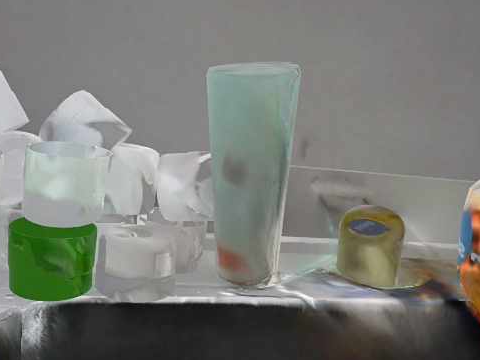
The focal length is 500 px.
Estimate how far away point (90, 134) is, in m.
0.41
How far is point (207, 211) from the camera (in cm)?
42.9
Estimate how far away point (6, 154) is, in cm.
43.0
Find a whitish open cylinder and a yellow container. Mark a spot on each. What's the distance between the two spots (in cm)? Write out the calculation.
Whitish open cylinder: pixel (62, 199), depth ≈ 35.9 cm
Yellow container: pixel (373, 237), depth ≈ 44.4 cm
Offset across the image ≈ 25.0 cm
Depth offset = 44.4 − 35.9 = 8.5 cm
Straight-line distance = √(offset across the image² + depth offset²) = √(25.0² + 8.5²) = 26.4 cm
